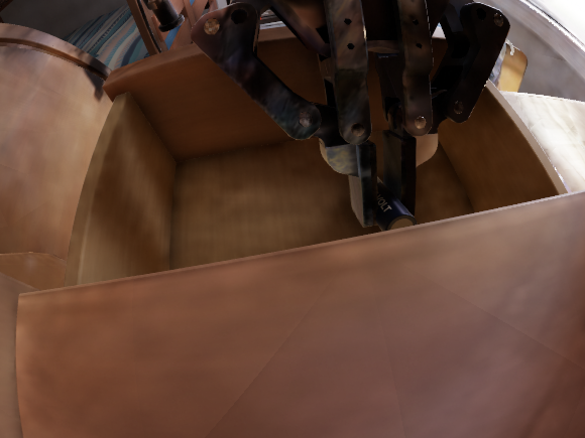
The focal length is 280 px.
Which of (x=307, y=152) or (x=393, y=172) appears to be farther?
(x=307, y=152)

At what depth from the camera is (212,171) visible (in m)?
0.17

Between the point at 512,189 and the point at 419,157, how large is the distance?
0.171ft

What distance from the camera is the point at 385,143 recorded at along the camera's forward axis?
0.396 ft

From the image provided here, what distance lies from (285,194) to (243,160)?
38 mm

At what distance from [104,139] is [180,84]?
48 millimetres

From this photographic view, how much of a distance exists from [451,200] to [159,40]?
123.1 centimetres

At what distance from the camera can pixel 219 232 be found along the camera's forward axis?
0.15 meters

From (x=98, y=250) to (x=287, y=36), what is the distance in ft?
0.40

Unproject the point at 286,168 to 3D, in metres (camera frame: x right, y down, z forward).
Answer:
(-0.003, -0.030, 0.166)

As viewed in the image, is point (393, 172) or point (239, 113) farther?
point (239, 113)

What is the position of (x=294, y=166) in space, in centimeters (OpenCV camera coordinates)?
(0.1, -3.1, 16.6)

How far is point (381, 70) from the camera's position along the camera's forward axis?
10.6 centimetres

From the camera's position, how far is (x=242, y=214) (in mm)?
153

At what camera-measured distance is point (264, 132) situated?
0.549 ft

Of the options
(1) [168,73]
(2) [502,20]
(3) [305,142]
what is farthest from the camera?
(3) [305,142]

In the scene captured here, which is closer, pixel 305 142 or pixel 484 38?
pixel 484 38

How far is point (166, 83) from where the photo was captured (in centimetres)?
12.4

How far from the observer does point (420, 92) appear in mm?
91

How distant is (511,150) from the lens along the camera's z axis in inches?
3.94

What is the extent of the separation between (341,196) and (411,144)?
57mm

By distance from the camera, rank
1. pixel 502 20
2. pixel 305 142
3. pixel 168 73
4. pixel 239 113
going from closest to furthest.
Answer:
pixel 502 20 → pixel 168 73 → pixel 239 113 → pixel 305 142

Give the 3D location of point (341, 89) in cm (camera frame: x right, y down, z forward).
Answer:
(1.6, -4.5, 9.1)
